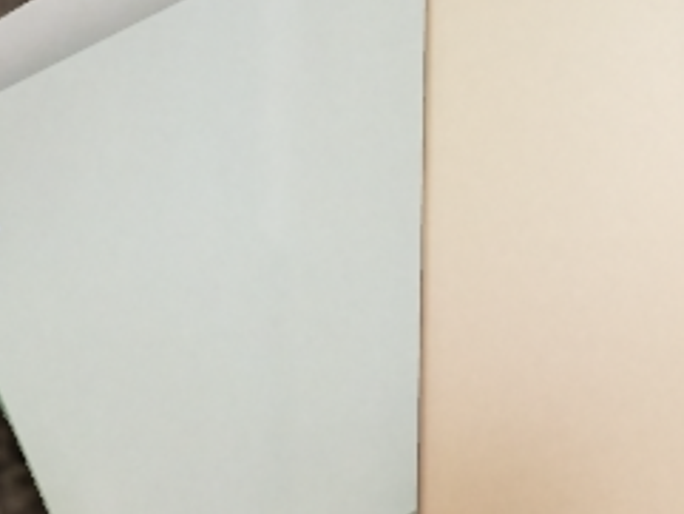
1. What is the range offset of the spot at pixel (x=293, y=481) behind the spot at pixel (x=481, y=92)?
0.061 m
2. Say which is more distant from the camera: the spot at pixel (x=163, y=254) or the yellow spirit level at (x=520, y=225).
the spot at pixel (x=163, y=254)
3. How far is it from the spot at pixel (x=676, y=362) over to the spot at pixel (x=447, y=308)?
0.013 m
